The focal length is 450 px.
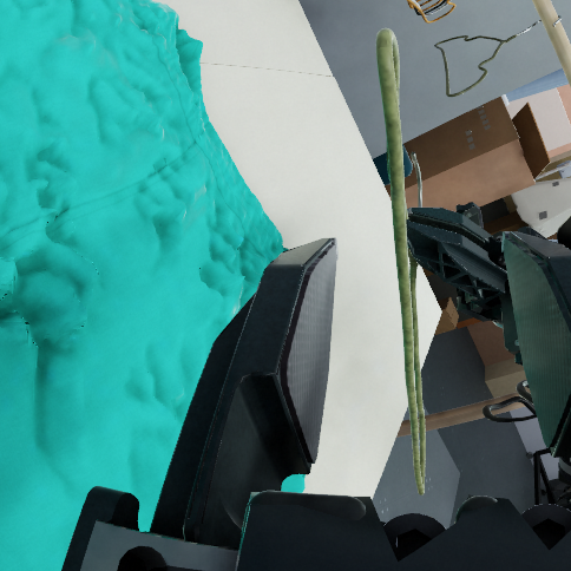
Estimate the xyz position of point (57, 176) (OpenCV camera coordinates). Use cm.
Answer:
(-12.0, -5.1, 20.9)

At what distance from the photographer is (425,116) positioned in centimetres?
110.6

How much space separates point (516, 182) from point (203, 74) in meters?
1.410

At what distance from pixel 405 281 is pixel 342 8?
881 mm

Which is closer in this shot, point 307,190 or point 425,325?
point 307,190

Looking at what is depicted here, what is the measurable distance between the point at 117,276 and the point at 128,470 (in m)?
0.097

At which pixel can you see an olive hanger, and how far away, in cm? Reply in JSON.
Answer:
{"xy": [392, 77], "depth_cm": 10.0}

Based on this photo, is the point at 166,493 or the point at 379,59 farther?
the point at 379,59

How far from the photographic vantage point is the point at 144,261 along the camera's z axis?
0.250 metres

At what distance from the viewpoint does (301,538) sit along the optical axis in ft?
0.092

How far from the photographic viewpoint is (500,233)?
10.07 inches

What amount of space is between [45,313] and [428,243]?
0.191 metres

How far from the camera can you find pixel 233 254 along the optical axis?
0.985ft

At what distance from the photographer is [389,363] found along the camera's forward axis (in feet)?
1.536

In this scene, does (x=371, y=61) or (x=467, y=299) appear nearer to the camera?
(x=467, y=299)

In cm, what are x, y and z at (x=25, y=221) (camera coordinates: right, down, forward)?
(-12.5, -2.6, 19.0)

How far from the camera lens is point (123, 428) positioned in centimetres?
20.8

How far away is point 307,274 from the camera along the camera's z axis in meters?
0.080
